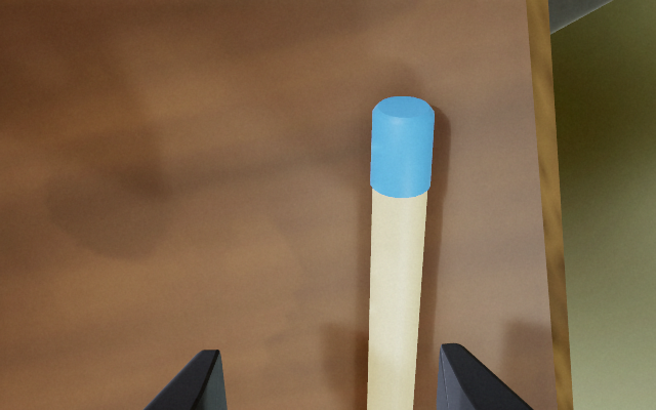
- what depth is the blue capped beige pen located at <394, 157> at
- 12.0cm.
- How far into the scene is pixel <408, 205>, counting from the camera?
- 12.5cm.
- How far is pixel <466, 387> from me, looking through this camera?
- 9.5cm.
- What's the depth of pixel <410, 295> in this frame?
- 13.5cm.
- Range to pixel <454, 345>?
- 11.1cm.
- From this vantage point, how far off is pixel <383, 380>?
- 14.5cm.
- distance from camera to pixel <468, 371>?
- 10.0cm.
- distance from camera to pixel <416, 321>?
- 14.0cm.
